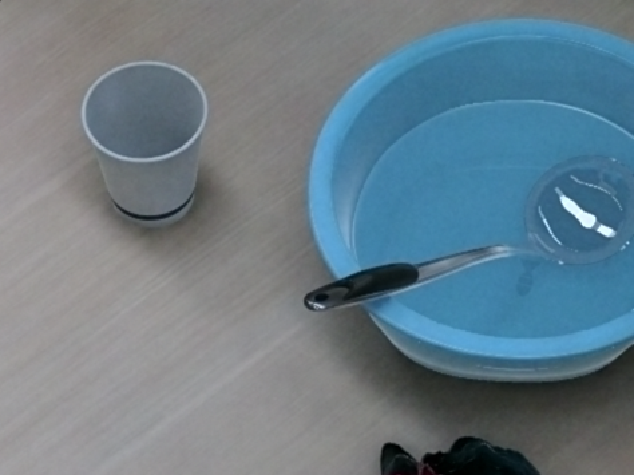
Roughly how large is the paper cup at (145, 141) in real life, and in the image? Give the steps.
Real size ≈ 10.8 cm
Edges: (145, 61), (145, 227)
Apparent size = 227 - 61 = 166 px
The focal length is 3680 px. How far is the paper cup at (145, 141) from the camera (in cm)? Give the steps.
Distance = focal length * real size / apparent size = 3680 * 10.8 / 166 = 239.4 cm
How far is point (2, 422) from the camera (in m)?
2.303
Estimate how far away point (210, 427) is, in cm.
229.0
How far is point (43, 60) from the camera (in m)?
2.454
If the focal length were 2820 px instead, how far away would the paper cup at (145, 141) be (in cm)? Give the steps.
Distance = focal length * real size / apparent size = 2820 * 10.8 / 166 = 183.5 cm
